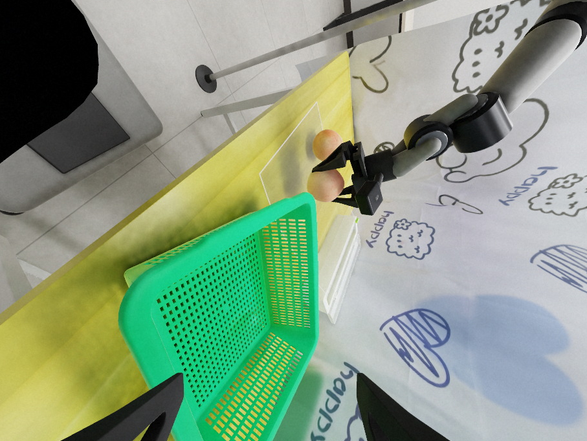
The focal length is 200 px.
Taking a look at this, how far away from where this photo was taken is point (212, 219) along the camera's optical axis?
0.280 m

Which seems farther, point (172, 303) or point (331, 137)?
point (331, 137)

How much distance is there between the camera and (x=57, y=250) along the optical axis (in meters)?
0.628

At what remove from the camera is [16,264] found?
1.236 ft

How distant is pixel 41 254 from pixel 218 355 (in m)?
0.752

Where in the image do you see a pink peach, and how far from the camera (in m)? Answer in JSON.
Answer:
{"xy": [331, 189], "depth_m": 0.387}

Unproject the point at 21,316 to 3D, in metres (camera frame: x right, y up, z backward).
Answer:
(-0.210, -0.074, -0.143)

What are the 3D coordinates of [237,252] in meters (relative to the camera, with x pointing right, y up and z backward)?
(-0.097, -0.055, -0.324)

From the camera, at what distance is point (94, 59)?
0.011 meters

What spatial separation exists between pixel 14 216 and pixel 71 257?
0.606 ft

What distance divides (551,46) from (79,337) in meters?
0.633

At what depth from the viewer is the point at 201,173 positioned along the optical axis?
0.836ft

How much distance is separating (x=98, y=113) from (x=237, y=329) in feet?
2.290

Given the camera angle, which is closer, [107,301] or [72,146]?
[107,301]

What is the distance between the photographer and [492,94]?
267 mm

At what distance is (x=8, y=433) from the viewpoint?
145 millimetres

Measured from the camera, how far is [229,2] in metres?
1.040

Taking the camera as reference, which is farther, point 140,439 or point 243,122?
point 243,122
